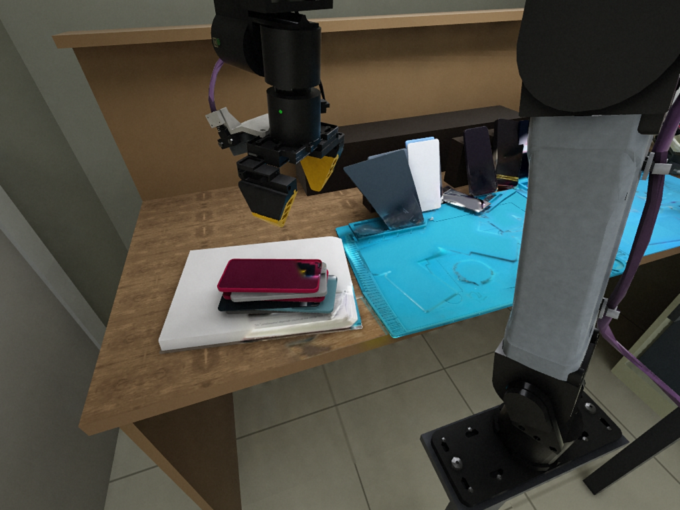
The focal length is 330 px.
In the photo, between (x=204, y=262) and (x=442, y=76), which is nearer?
(x=204, y=262)

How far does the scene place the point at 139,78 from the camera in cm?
66.5

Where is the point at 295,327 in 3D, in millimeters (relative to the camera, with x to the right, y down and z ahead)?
(-65, 106, 478)

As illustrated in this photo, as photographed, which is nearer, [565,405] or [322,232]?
[565,405]

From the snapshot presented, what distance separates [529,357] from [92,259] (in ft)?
5.39

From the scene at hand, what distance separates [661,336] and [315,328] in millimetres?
1406

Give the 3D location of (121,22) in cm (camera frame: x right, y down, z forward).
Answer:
(-82.3, -87.6, 123.4)

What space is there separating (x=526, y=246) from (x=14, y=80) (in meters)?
1.66

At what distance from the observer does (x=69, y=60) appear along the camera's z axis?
1.25 metres

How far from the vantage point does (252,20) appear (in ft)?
1.02

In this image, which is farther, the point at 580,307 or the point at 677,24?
the point at 580,307

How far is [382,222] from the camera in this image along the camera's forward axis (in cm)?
70.0

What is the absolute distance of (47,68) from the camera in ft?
4.08

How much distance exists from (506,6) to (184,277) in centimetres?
200.9

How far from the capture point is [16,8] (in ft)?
3.70

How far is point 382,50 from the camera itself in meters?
0.78

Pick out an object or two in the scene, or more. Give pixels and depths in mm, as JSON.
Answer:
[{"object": "dark grey panel", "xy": [393, 181], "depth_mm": 669}, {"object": "dark phone", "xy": [486, 184], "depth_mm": 763}, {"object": "blue silicone mat", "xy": [437, 273], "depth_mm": 573}]

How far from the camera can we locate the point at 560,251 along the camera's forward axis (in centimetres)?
21.3
